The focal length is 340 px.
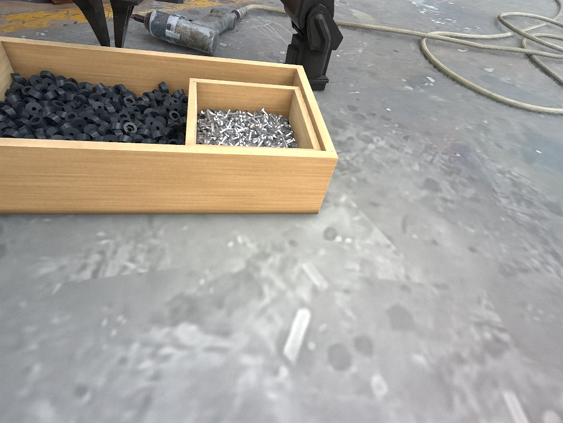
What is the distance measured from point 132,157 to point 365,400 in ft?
0.93

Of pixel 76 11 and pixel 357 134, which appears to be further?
pixel 76 11

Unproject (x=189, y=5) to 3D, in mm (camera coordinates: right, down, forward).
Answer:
(-207, -465, 770)

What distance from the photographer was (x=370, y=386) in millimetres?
279

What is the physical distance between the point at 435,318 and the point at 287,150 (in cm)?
21.8

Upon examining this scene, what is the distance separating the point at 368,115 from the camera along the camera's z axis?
1.875 feet

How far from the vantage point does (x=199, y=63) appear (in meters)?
0.43

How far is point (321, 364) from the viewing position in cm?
28.4

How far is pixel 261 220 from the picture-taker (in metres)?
0.38

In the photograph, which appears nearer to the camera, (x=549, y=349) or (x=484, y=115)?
(x=549, y=349)

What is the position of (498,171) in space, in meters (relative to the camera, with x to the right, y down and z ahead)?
(0.333, -0.061, 0.522)

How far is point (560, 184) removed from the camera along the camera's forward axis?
1.728ft

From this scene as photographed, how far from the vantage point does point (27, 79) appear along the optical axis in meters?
0.41

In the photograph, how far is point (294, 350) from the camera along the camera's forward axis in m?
0.29

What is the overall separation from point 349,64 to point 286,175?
1.522 ft

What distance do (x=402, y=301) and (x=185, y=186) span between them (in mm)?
244

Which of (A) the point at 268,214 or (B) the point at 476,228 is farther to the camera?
(B) the point at 476,228
